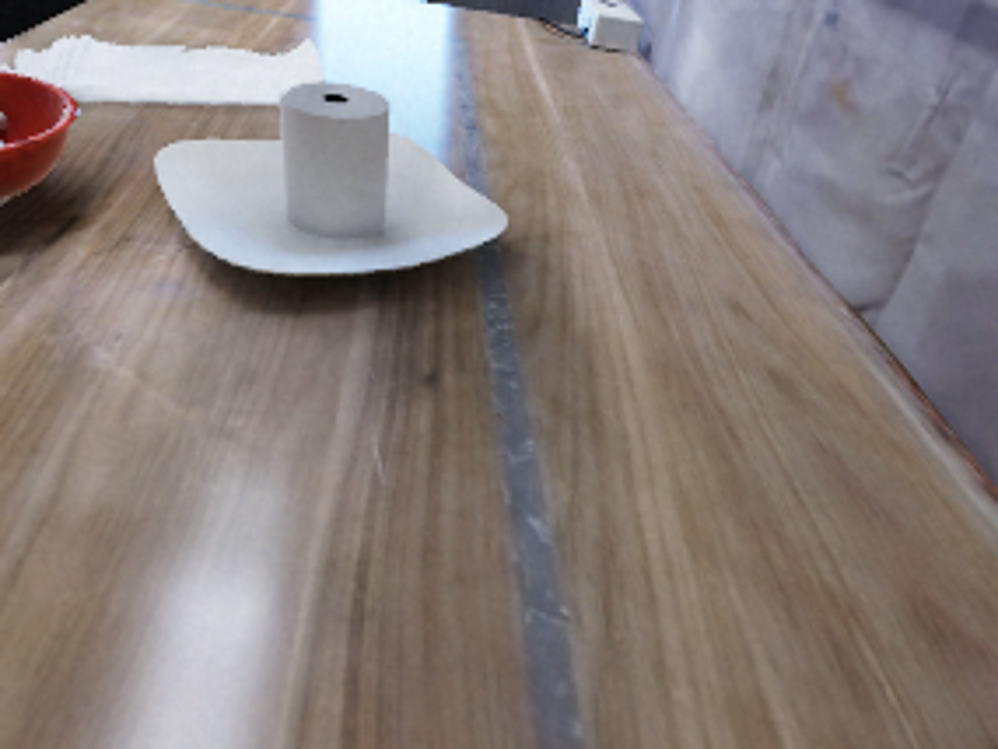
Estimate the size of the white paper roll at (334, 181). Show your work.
True size ≈ 9.8 cm
Edge pixels: (334, 84), (334, 237)
Size in the image = 237 - 84 = 153 px
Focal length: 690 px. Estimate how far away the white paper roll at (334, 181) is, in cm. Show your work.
Depth = focal length × true size / size in the image = 690 × 9.8 / 153 = 44.2 cm
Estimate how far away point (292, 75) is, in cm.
70.1
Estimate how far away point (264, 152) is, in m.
0.54
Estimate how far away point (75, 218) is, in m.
0.45
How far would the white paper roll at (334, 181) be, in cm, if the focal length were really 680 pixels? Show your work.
Depth = focal length × true size / size in the image = 680 × 9.8 / 153 = 43.6 cm
